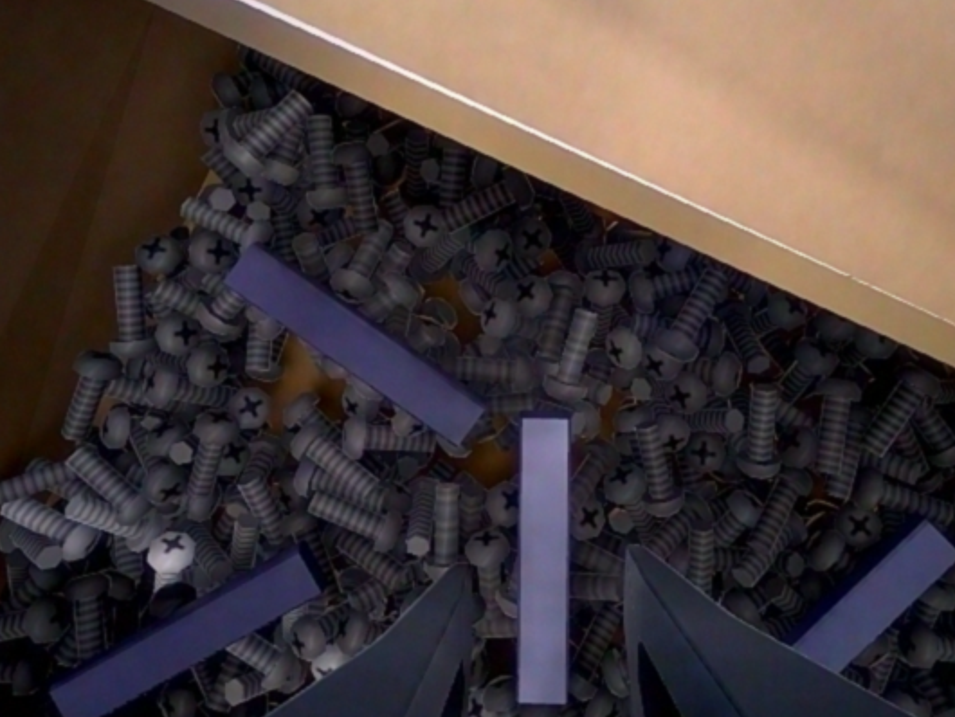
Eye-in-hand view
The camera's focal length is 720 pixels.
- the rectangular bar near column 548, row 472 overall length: 2.0 inches
